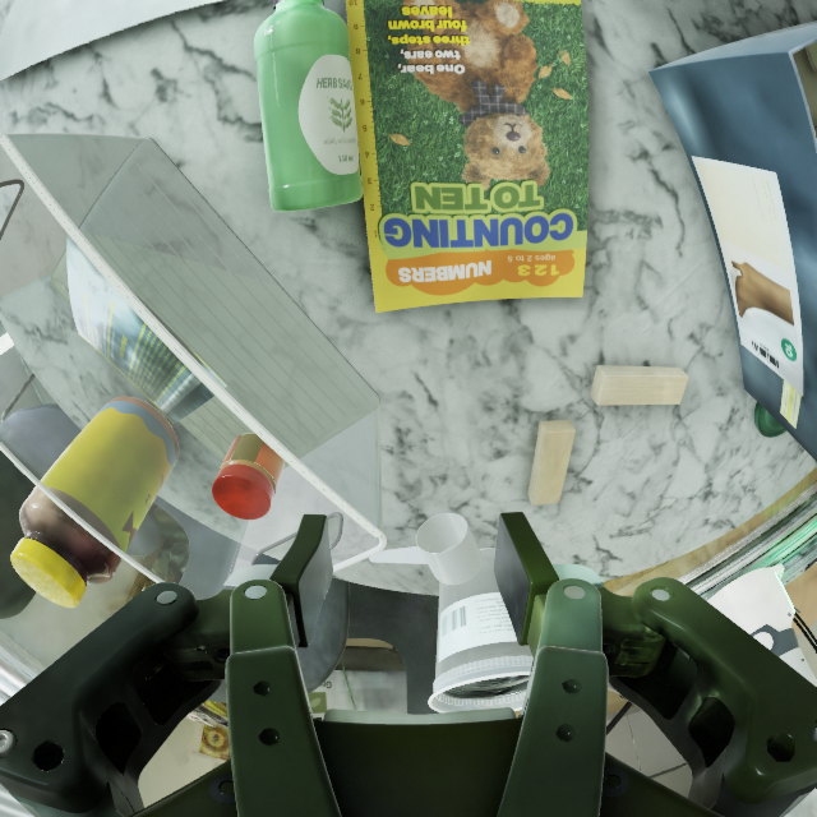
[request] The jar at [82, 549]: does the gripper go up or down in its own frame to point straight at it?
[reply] Down.
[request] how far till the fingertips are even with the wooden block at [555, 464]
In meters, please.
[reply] 0.176 m.
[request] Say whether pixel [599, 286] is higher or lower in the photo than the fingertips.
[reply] Higher.
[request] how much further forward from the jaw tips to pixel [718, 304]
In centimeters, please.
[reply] 14.5 cm.
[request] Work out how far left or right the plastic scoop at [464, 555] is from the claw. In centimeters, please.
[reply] 4.4 cm right.
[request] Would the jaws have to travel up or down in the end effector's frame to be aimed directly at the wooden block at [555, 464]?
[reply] Down.
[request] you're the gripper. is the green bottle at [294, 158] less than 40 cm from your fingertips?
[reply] Yes.
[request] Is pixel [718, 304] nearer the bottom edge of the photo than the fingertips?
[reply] No.
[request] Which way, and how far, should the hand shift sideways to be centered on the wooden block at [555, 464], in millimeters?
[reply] 111 mm right.
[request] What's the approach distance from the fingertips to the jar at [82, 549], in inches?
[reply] 2.0 in.
